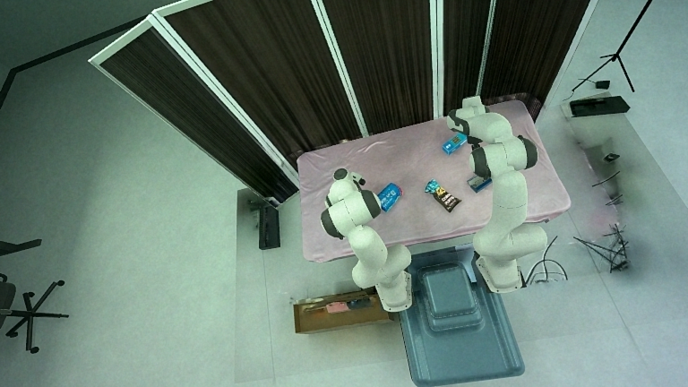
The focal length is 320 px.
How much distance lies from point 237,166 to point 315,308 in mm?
1107

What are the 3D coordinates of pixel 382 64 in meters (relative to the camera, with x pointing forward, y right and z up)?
(1.638, 0.194, 0.659)

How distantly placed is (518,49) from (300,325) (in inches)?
85.95

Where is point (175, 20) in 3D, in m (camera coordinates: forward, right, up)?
(1.361, -0.715, 0.734)

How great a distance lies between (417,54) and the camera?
1.584 m

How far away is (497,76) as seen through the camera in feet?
6.781

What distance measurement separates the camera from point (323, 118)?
6.561 ft

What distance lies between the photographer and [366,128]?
83.88 inches

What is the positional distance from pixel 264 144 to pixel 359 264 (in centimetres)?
123.1

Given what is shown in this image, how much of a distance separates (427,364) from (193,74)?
1922 millimetres

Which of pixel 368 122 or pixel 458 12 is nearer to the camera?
pixel 458 12

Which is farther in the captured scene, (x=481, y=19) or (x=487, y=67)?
(x=487, y=67)

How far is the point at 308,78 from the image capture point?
1.694 meters

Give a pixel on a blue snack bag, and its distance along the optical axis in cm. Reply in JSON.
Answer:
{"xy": [388, 194], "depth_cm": 177.2}

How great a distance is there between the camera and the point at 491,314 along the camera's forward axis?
1.747m

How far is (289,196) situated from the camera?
273.5 cm

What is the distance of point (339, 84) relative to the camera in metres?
1.746

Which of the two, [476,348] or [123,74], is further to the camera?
[476,348]
